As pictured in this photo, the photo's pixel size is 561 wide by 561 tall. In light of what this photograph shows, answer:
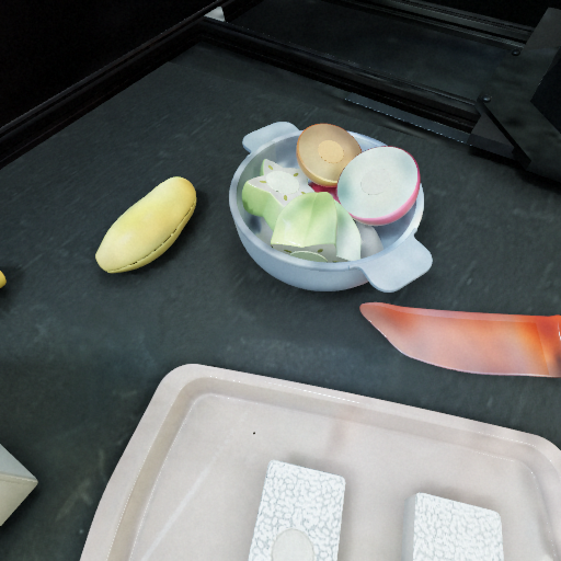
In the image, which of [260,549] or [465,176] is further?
[465,176]

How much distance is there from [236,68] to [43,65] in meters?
0.19

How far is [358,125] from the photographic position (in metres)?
0.37

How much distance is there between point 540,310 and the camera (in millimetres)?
257

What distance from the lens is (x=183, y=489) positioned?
0.655ft

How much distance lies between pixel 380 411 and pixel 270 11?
517 mm

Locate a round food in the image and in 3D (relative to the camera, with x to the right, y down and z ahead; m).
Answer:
[386, 178], at (0.062, -0.060, 0.233)

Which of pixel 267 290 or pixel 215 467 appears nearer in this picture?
pixel 215 467

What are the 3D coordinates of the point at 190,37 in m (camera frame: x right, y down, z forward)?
(-0.105, -0.281, 0.459)

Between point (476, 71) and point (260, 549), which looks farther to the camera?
point (476, 71)

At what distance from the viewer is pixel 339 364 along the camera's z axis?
0.24m

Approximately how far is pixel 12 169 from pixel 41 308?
0.16 meters

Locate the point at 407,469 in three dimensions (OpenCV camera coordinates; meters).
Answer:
(0.065, 0.097, 0.203)

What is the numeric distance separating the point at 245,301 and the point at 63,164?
21.8cm

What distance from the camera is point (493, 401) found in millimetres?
224

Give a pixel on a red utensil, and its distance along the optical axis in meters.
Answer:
[480,332], 0.245 meters

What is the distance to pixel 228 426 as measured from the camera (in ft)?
0.71

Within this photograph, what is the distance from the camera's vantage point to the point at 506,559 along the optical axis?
181 mm

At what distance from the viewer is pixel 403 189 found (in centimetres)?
22.6
